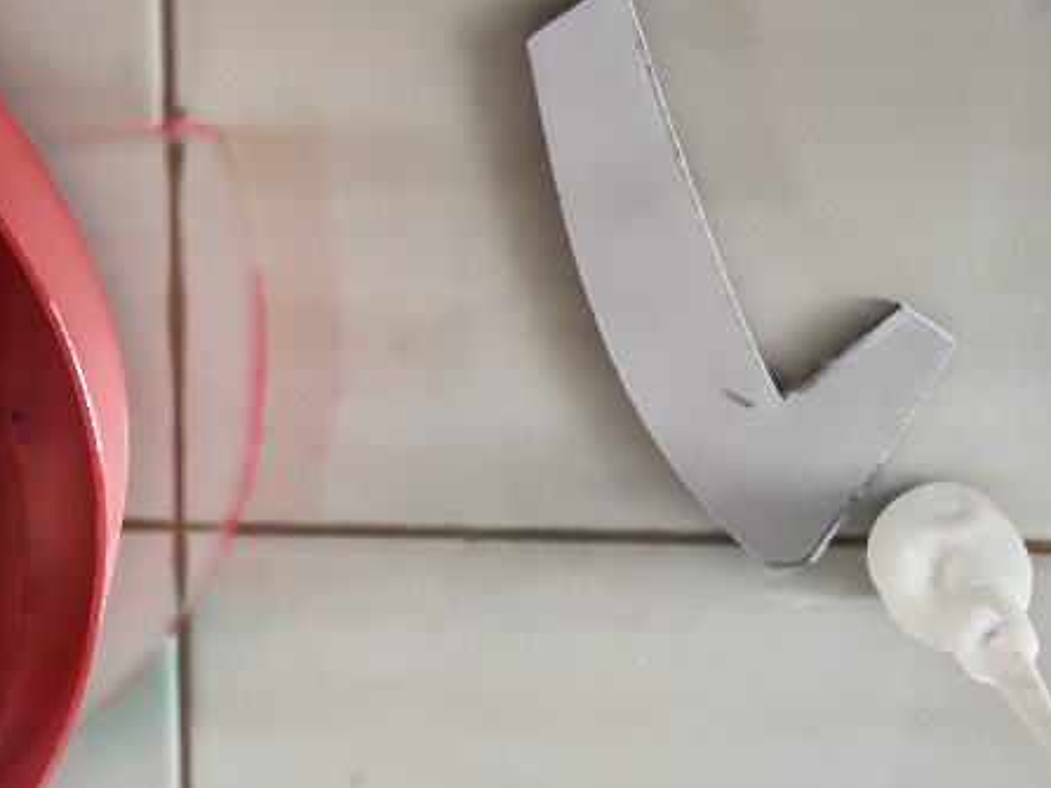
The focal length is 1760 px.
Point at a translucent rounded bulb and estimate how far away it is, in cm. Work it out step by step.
Position in the image: (946, 532)
Edge pixels: (882, 597), (1010, 525)
Size in the image = √((1010 − 882)² + (597 − 525)²) = 147 px
True size ≈ 3.2 cm
Depth = focal length × true size / size in the image = 1760 × 3.2 / 147 = 38.3 cm
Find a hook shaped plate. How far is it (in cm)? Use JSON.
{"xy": [626, 177], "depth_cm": 37.0}
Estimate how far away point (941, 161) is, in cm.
37.4
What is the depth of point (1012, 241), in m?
0.38
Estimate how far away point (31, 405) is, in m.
0.39
